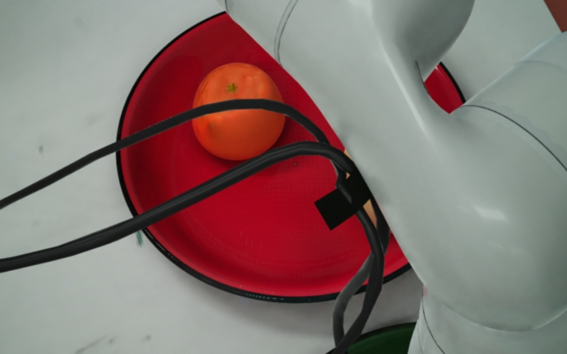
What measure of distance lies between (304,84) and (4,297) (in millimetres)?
526

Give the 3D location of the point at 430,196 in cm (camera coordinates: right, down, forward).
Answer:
(4.4, 0.6, 42.1)

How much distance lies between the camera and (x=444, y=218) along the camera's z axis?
0.418 metres

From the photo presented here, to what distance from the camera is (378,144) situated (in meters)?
0.440

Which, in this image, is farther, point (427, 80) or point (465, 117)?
point (427, 80)

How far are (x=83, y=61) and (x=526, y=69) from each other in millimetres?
648

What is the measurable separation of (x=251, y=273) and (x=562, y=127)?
0.545m

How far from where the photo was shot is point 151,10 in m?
1.074

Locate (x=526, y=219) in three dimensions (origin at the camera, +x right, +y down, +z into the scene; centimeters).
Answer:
(7.0, 1.2, 41.1)

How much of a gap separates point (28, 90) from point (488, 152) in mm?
668

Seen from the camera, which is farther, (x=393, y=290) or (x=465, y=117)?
(x=393, y=290)

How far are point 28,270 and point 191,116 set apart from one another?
42.1 cm

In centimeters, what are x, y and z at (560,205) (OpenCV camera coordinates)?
(8.0, 0.8, 41.4)

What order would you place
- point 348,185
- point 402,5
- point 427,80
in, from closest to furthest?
point 402,5 < point 348,185 < point 427,80

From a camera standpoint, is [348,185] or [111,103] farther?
[111,103]

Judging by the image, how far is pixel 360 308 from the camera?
0.945 m

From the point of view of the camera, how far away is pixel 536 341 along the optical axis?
495 mm

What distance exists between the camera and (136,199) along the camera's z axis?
948 mm

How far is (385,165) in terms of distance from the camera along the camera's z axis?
439 mm

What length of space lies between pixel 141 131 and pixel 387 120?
0.188 m

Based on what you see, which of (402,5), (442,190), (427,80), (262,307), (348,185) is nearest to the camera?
(442,190)

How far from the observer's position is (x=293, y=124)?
3.331 feet

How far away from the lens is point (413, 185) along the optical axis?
427mm
